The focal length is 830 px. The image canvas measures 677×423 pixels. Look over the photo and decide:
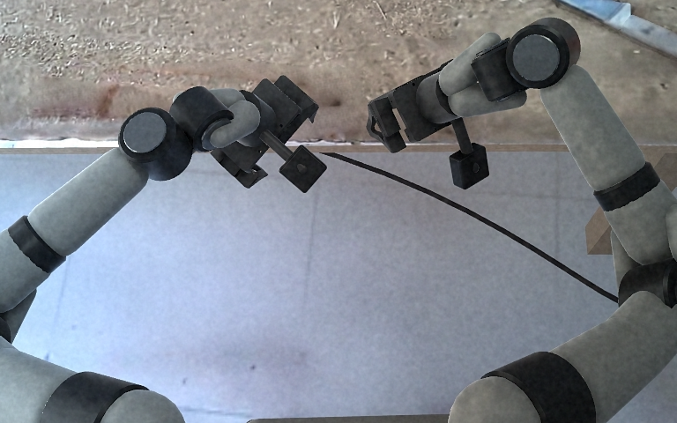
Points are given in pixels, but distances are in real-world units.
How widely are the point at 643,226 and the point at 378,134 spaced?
339mm

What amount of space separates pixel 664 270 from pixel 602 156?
0.126 meters

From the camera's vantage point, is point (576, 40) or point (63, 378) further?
point (576, 40)

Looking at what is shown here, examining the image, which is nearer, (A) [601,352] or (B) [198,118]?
(A) [601,352]

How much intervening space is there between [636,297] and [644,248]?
0.054 metres

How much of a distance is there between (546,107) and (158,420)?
48.4 centimetres

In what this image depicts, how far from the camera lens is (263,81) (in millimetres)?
1010

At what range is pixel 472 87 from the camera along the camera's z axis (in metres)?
0.907

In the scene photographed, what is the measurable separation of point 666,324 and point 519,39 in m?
0.308

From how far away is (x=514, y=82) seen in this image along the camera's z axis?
868mm

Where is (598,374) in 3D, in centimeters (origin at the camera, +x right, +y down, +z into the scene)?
(22.3, 14.0, 71.1)

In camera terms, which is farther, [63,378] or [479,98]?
[479,98]

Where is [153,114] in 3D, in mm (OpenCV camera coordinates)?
(-192, -101, 861)

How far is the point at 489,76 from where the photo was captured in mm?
874

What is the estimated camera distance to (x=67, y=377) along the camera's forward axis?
0.730 meters

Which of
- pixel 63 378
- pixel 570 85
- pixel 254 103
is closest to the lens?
pixel 63 378

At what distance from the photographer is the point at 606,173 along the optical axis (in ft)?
2.705

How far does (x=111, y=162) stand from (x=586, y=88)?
487 millimetres

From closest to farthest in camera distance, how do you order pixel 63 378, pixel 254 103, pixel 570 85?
pixel 63 378 < pixel 570 85 < pixel 254 103

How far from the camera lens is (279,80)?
1.036 m

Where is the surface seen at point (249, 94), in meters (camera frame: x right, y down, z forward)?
(-0.104, -0.135, 0.961)

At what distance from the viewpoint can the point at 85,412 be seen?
2.232ft

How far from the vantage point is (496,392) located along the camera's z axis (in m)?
0.669
